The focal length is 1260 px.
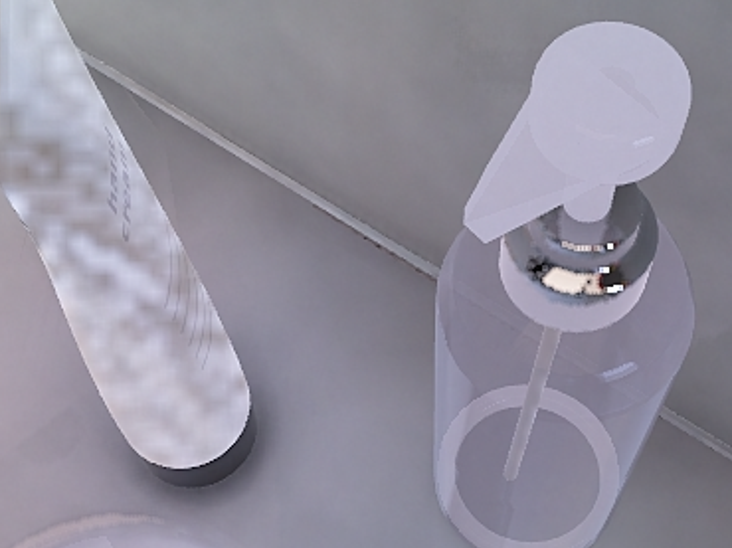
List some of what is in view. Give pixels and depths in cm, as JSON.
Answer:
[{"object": "clear pump bottle", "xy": [614, 337], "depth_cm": 25.0}]

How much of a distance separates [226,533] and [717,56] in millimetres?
211

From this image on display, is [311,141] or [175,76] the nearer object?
[311,141]

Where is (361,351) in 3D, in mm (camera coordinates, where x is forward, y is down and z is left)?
(405, 25, 2)

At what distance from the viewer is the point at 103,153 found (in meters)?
0.254

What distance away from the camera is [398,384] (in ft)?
1.310

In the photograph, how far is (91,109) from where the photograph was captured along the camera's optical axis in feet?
0.832

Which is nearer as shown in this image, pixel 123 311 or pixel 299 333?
pixel 123 311

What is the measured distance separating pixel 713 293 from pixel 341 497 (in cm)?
13.1

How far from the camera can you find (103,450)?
0.394 m

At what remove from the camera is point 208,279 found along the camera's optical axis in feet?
1.375

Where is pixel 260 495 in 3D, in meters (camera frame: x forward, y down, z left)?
(0.385, 0.068, 0.032)

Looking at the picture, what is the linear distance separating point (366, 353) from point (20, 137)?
0.206 m

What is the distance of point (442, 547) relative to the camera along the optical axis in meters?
0.375

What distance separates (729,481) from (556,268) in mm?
173

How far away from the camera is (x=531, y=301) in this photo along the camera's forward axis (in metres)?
0.246

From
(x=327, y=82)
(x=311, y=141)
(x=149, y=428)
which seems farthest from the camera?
(x=311, y=141)

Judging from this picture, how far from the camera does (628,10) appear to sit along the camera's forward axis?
10.01 inches
